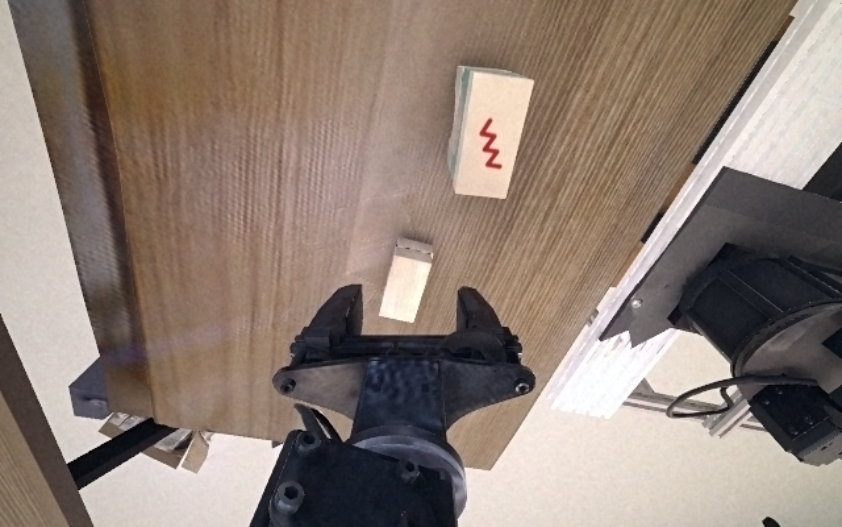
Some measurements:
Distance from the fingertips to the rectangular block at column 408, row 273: 0.078 meters.
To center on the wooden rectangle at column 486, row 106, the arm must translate right.
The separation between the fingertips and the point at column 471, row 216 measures 0.115 meters.
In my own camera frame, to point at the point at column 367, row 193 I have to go up.
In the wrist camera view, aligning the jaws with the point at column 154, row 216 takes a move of 0.205 meters left and 0.024 meters up.
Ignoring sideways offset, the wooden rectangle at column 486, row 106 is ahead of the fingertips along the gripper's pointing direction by 0.014 meters.
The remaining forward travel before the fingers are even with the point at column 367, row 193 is 0.098 meters.
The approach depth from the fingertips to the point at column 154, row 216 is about 0.099 meters.
